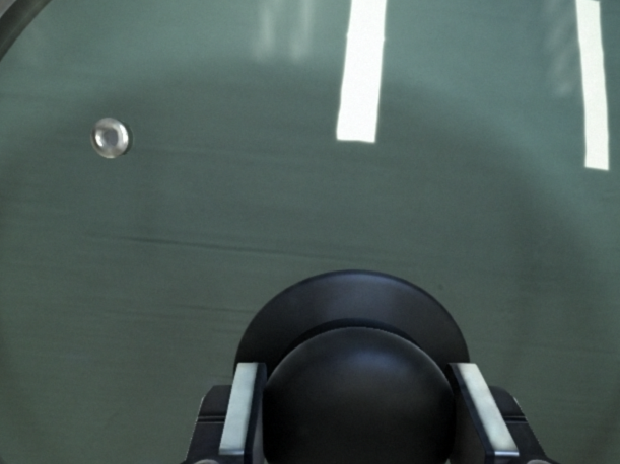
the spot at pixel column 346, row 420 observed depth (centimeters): 13.8
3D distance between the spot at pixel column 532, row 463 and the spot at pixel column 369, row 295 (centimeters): 5.4
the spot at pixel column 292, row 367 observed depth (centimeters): 14.2
